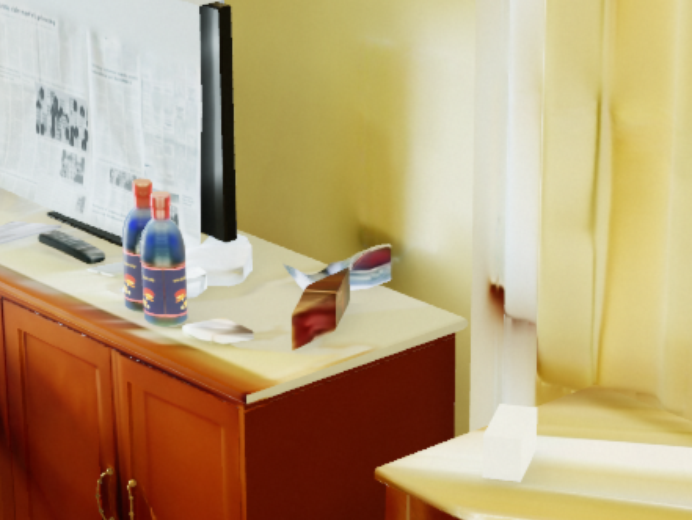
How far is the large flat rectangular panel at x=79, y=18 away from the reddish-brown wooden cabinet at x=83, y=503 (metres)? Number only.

0.93

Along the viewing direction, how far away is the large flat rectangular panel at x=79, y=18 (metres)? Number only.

4.71

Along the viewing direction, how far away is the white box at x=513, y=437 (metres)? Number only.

3.75

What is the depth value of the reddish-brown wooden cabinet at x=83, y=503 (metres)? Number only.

4.54

